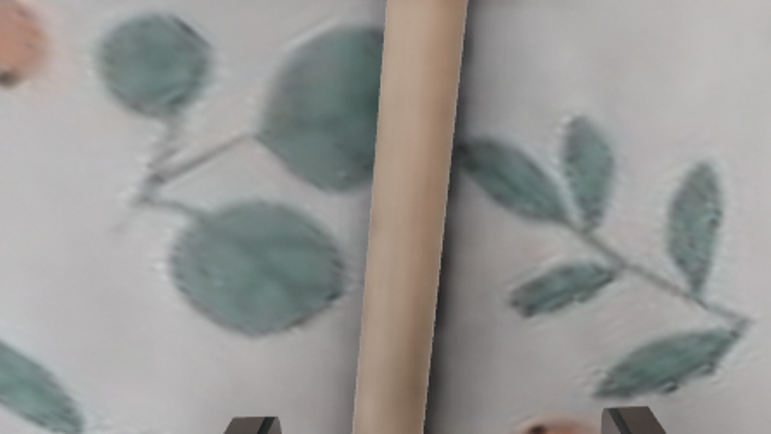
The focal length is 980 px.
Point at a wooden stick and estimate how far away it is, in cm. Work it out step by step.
Location: (431, 89)
Edge pixels: (363, 307), (435, 314)
Size in the image = sqrt((435 - 363)^2 + (314 - 307)^2) = 72 px
True size ≈ 1.5 cm
Distance = focal length * true size / size in the image = 980 * 1.5 / 72 = 20.4 cm
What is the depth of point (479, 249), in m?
0.211
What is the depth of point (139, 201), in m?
0.207
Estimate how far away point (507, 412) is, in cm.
22.0
